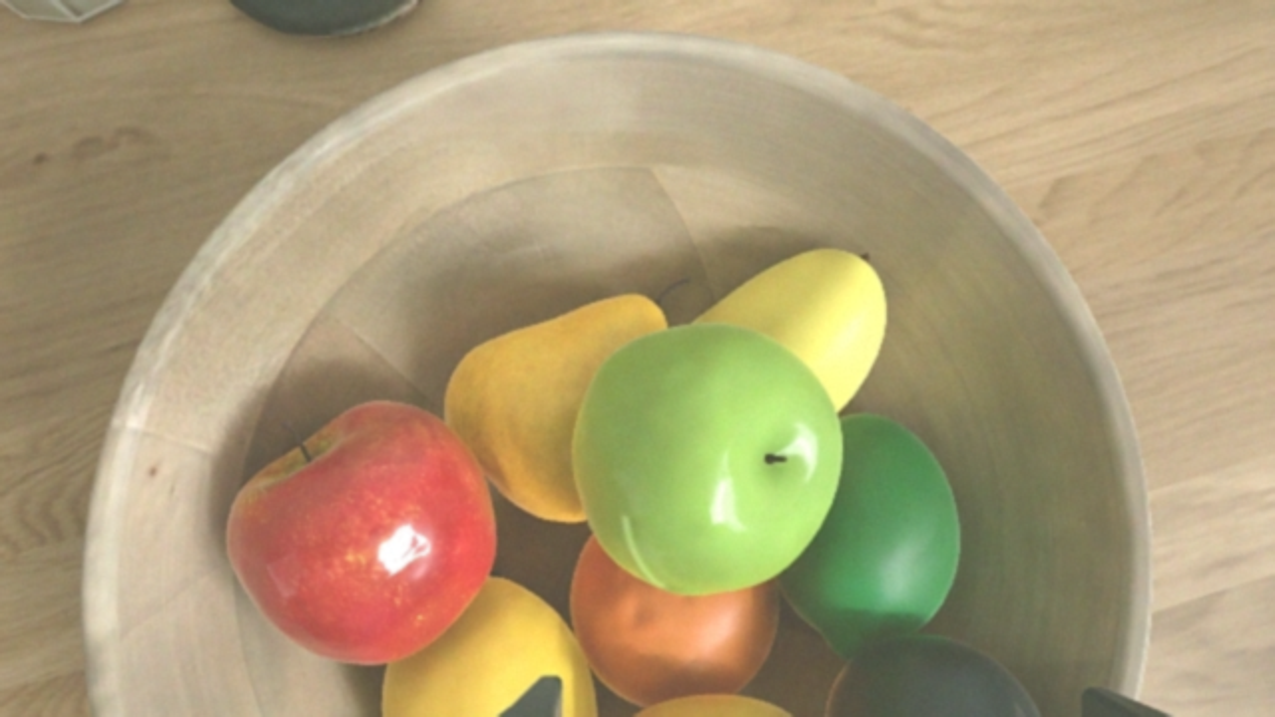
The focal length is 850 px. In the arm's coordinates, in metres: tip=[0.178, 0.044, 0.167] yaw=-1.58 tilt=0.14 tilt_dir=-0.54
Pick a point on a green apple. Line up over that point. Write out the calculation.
Green apple: at (674, 504)
Going straight down, the gripper lands at: (693, 622)
Offset right in the picture ≈ -0.014 m
Offset up in the picture ≈ 0.038 m
Picture right, in the arm's axes = (cos(yaw), sin(yaw)) = (cos(-1.58), sin(-1.58)) = (-0.009, -1.000)
Picture up, in the arm's axes = (-sin(yaw), cos(yaw)) = (1.000, -0.009)
Move = offset right × picture right + offset up × picture up = -0.014 × (-0.009, -1.000) + 0.038 × (1.000, -0.009) = (0.038, 0.014) m
Target = tip + move = (0.178, 0.044) + (0.038, 0.014) = (0.216, 0.058) m
Distance to move = √(0.038² + 0.014²) = 0.040 m
Lined up before moving (within 0.02 m)? 0.040 ≥ 0.02, so no
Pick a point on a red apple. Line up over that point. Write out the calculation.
Red apple: at (351, 510)
Going straight down, the gripper lands at: (693, 622)
Offset right in the picture ≈ -0.101 m
Offset up in the picture ≈ 0.035 m
Picture right, in the arm's axes = (cos(yaw), sin(yaw)) = (cos(-1.58), sin(-1.58)) = (-0.009, -1.000)
Picture up, in the arm's axes = (-sin(yaw), cos(yaw)) = (1.000, -0.009)
Move = offset right × picture right + offset up × picture up = -0.101 × (-0.009, -1.000) + 0.035 × (1.000, -0.009) = (0.036, 0.101) m
Target = tip + move = (0.178, 0.044) + (0.036, 0.101) = (0.214, 0.145) m
Distance to move = √(0.036² + 0.101²) = 0.107 m
Lined up before moving (within 0.02 m)? 0.107 ≥ 0.02, so no
